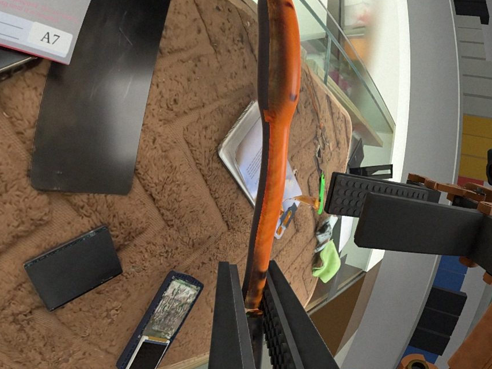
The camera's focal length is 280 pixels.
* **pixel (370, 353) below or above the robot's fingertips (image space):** below
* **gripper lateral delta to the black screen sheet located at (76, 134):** left: 0.100 m
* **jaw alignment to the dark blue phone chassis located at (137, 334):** left: 0.078 m / down: 0.107 m
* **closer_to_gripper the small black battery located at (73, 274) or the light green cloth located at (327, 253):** the small black battery
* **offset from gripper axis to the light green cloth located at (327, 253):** right: 0.204 m / down: 0.164 m
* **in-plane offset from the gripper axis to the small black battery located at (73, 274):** left: 0.109 m / down: 0.031 m
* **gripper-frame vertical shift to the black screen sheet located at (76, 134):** up: 0.062 m
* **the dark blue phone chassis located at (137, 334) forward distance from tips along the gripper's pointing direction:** 0.079 m
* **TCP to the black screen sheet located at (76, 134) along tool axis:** 0.064 m
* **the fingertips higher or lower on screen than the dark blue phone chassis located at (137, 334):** higher
